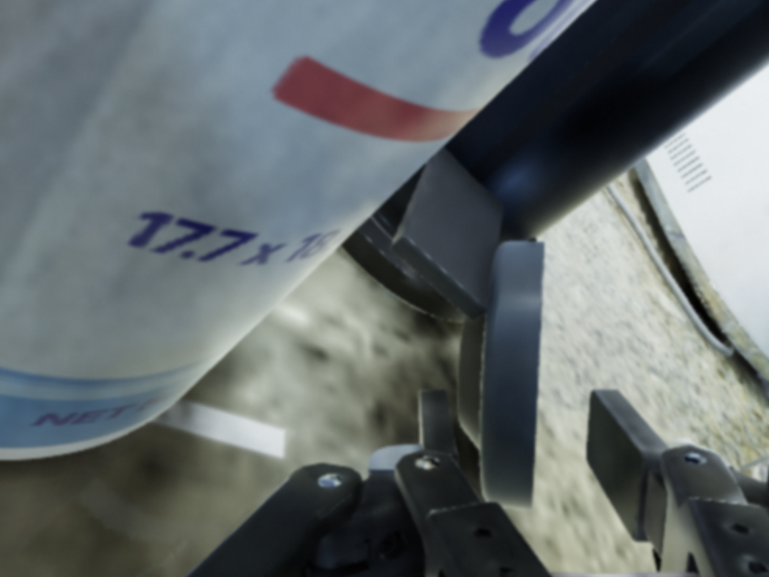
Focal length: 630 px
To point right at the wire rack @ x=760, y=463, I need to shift 0.205 m to the right and 0.132 m down.
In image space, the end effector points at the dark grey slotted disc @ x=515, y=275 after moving up.
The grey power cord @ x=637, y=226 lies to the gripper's right.
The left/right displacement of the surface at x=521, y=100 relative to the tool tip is 0.011 m to the right.
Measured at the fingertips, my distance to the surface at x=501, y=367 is 0.015 m.
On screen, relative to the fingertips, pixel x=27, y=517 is lower.
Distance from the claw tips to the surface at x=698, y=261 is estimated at 0.448 m.
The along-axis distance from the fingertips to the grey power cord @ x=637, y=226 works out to 0.401 m.
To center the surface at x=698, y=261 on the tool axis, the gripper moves 0.231 m to the right and 0.030 m down.
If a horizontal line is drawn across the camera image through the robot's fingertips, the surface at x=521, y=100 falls above it.
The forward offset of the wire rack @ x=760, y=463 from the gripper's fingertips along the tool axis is 0.212 m.
